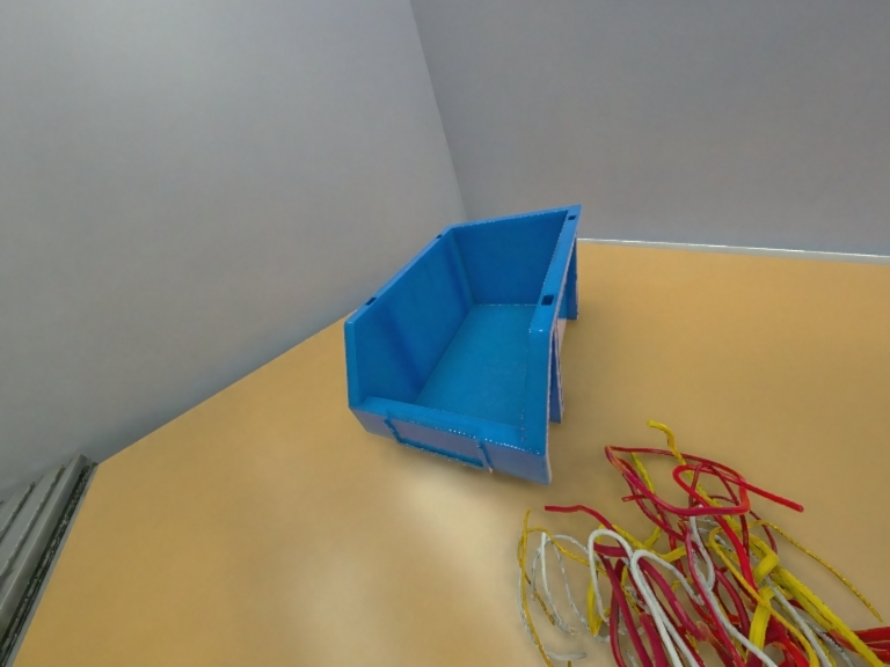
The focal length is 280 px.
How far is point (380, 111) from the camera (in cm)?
48.6
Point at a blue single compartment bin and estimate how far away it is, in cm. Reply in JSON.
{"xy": [473, 382], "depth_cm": 27.9}
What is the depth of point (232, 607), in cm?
18.6
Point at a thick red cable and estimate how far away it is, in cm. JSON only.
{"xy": [700, 631], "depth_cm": 8.3}
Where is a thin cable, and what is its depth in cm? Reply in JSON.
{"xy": [577, 631], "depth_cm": 12.2}
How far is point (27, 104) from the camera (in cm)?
29.0
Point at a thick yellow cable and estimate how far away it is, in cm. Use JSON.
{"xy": [777, 577], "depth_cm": 11.8}
